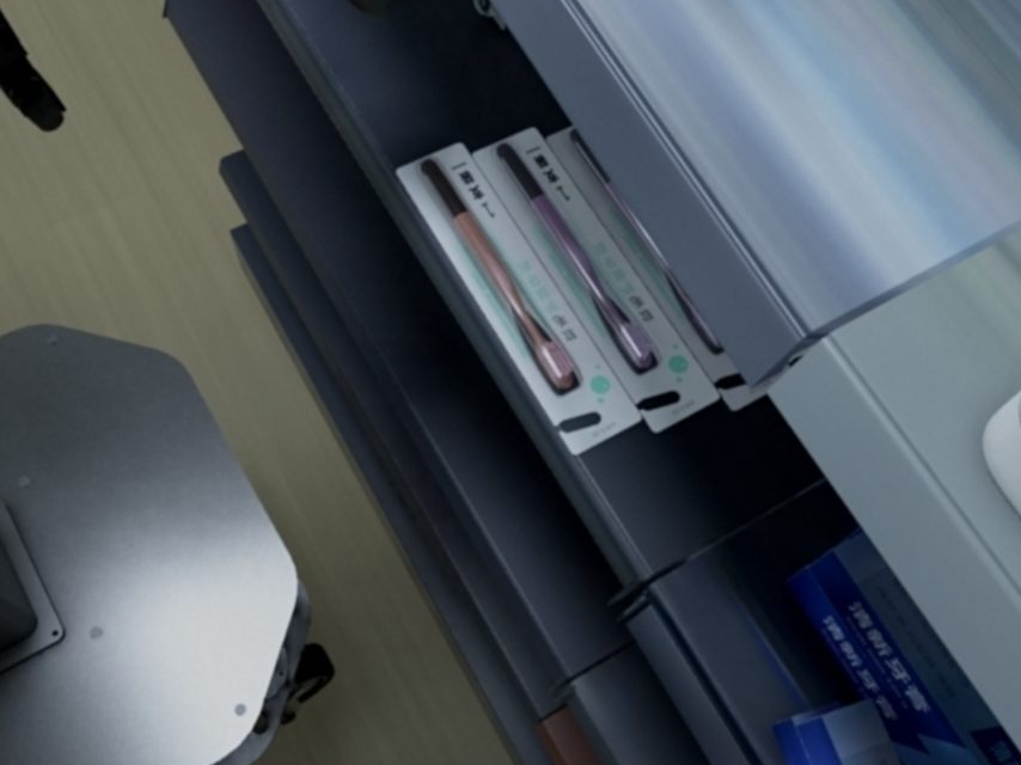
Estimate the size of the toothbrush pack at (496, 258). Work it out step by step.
Actual size ≈ 22.9 cm
Edges: (430, 154), (608, 437)
Apparent size = sqrt((608 - 430)^2 + (437 - 154)^2) = 334 px
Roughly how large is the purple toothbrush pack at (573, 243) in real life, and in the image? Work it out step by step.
Actual size ≈ 23.0 cm
Edges: (504, 139), (688, 415)
Apparent size = sqrt((688 - 504)^2 + (415 - 139)^2) = 332 px
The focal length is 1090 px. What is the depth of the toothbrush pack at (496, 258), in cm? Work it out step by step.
Distance = focal length * actual size / apparent size = 1090 * 22.9 / 334 = 74.7 cm
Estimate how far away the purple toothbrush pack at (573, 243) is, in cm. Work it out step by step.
Distance = focal length * actual size / apparent size = 1090 * 23.0 / 332 = 75.5 cm
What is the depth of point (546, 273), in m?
0.731
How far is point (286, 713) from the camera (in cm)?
142.6
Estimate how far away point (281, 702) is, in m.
1.289
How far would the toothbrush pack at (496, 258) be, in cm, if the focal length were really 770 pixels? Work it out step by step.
Distance = focal length * actual size / apparent size = 770 * 22.9 / 334 = 52.8 cm
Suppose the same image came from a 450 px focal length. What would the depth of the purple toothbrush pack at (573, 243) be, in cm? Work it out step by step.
Distance = focal length * actual size / apparent size = 450 * 23.0 / 332 = 31.2 cm
